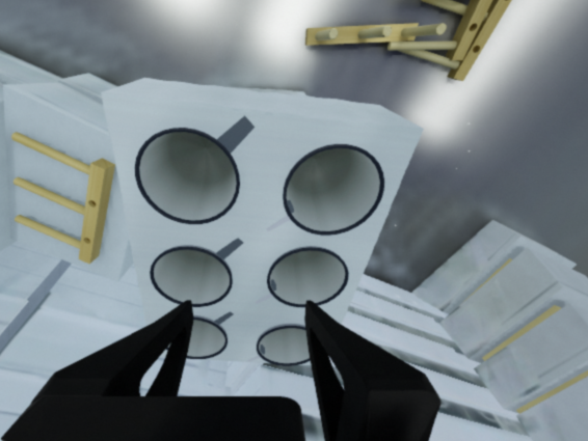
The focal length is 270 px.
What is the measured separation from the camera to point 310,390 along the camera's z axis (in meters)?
0.314

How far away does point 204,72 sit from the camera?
14.33 inches

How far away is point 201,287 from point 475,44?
0.439 m

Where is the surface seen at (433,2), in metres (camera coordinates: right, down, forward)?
(0.160, -0.261, 0.356)

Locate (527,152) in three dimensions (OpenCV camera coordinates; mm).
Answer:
(362, -108, 493)

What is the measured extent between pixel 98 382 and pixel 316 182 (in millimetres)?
162

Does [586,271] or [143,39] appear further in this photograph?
[586,271]

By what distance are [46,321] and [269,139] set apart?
43.7 centimetres

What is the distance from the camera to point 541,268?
466 millimetres

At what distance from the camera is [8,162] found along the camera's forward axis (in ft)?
0.848

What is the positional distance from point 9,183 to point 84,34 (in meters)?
0.211

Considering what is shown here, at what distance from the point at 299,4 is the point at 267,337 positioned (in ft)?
1.264

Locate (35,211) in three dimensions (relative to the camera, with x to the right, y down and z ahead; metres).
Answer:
(-0.314, -0.011, 0.288)

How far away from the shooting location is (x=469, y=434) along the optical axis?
1.296 ft

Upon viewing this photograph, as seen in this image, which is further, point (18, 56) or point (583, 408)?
point (583, 408)

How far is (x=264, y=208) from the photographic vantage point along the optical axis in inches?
5.81

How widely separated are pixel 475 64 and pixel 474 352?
44.3 cm

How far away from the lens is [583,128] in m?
0.482

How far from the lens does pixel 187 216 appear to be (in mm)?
146

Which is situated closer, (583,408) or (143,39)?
(143,39)

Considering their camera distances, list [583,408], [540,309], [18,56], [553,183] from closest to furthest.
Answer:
[18,56]
[583,408]
[540,309]
[553,183]

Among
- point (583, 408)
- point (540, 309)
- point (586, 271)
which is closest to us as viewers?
point (583, 408)

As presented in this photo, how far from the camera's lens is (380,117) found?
147mm
